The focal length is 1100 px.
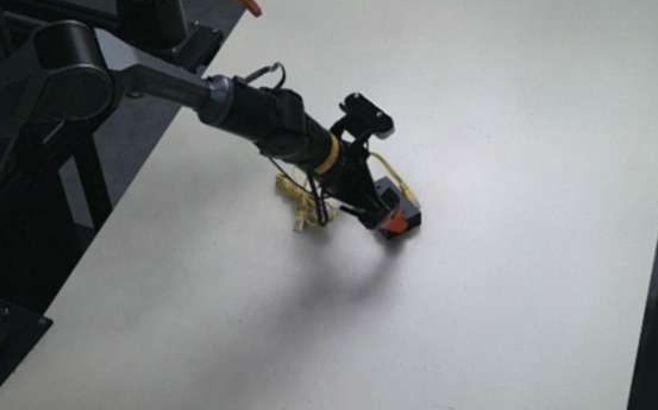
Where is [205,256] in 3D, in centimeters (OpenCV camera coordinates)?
(-15.9, 6.6, 140.9)

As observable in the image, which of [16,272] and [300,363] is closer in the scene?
[300,363]

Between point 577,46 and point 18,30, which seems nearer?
point 577,46

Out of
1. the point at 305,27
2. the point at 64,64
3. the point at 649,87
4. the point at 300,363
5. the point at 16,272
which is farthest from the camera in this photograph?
the point at 16,272

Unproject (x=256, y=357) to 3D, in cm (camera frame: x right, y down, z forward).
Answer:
(-8.5, 17.9, 129.0)

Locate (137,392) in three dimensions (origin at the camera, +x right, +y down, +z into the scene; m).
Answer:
(-0.221, 0.216, 1.261)

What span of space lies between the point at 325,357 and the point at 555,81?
0.599 m

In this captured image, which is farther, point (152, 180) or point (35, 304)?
point (35, 304)

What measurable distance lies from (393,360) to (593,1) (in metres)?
0.782

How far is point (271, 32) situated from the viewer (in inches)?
68.81

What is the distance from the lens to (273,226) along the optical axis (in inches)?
56.74

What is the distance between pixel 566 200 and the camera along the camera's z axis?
1.448m

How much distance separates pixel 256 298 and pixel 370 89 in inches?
16.85

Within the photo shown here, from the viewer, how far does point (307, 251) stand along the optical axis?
4.613ft

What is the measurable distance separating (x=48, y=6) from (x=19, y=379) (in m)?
0.775

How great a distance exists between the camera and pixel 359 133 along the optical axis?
4.319 feet

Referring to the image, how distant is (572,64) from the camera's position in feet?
5.413

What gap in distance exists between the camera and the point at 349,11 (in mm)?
1778

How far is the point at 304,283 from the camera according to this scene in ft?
4.487

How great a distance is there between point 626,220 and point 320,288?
1.328 ft

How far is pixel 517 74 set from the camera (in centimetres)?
164.1

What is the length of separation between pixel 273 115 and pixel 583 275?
0.442 metres

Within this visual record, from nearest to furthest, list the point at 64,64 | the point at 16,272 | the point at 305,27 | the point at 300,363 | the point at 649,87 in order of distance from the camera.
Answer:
the point at 64,64 < the point at 300,363 < the point at 649,87 < the point at 305,27 < the point at 16,272
